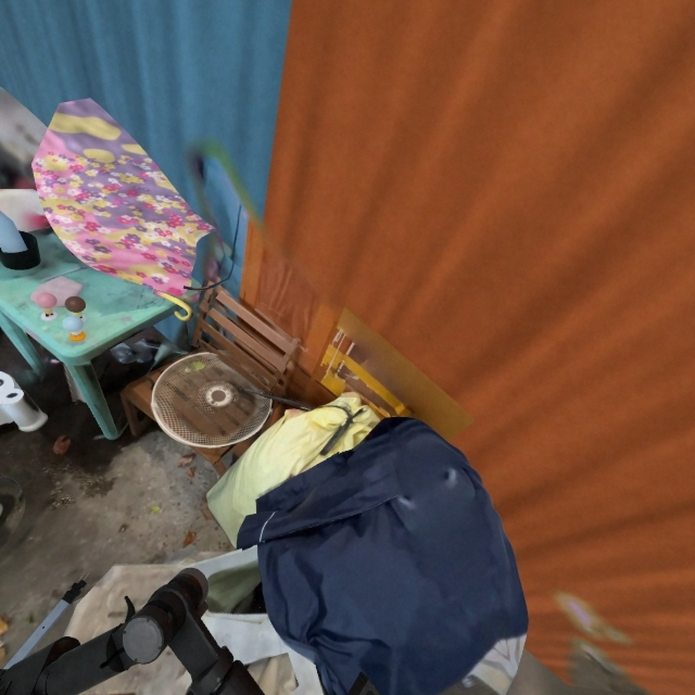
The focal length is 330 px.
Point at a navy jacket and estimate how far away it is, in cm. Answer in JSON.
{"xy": [399, 595], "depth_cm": 59.2}
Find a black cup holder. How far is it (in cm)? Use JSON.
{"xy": [23, 262], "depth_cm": 96.8}
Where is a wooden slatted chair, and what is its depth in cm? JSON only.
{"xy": [141, 390], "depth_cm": 115.6}
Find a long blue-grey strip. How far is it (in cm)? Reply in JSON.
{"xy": [64, 603], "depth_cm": 98.4}
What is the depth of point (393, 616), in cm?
58.5
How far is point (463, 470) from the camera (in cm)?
72.9
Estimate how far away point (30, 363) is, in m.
1.343
